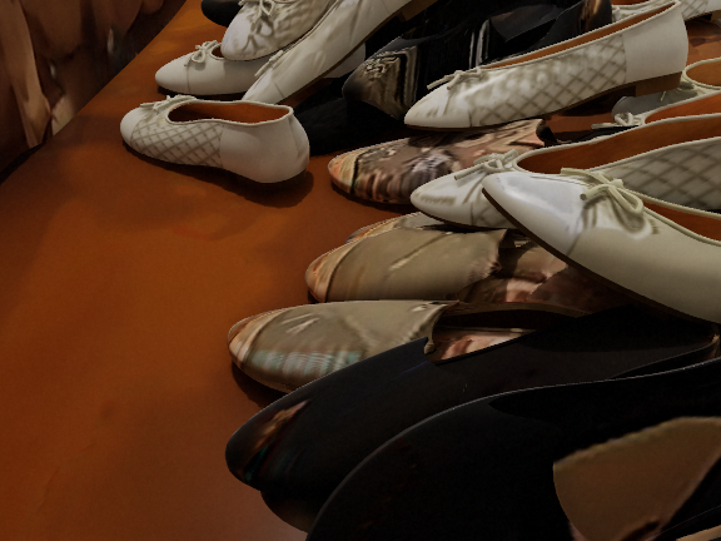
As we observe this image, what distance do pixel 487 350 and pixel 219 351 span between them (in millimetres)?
188

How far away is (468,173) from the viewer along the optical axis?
468 mm

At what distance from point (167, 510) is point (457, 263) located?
0.698 feet

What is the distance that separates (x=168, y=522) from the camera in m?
0.368

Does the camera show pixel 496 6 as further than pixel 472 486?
Yes

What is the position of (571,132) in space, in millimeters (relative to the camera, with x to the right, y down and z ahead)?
(193, -127, 660)

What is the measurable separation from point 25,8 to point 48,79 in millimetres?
73

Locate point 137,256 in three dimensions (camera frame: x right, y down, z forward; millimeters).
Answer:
(-178, -11, 558)

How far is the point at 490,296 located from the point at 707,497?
0.165 metres

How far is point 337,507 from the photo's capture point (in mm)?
258

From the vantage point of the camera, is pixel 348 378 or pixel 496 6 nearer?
pixel 348 378

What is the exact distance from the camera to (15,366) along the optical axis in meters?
0.469

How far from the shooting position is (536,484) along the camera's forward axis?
261 millimetres

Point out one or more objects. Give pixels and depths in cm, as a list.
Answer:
- white flat [215, 134]: 61.8 cm

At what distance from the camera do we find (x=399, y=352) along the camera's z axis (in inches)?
13.18

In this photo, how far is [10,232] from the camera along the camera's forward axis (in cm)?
60.1

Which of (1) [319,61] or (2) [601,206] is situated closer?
(2) [601,206]

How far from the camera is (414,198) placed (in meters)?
0.487
